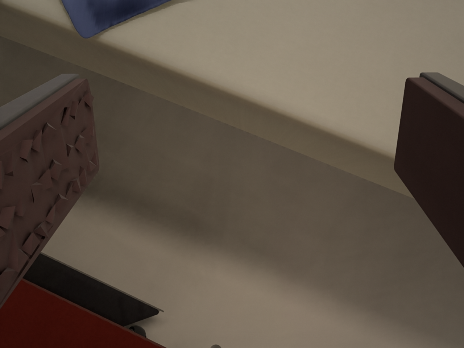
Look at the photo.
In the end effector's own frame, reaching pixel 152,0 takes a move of 7.2 centimetres to the left, 0.3 centimetres up and 29.3 centimetres forward.
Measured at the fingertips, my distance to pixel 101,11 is 31.3 centimetres.
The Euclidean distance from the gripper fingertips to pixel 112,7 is 31.1 centimetres.
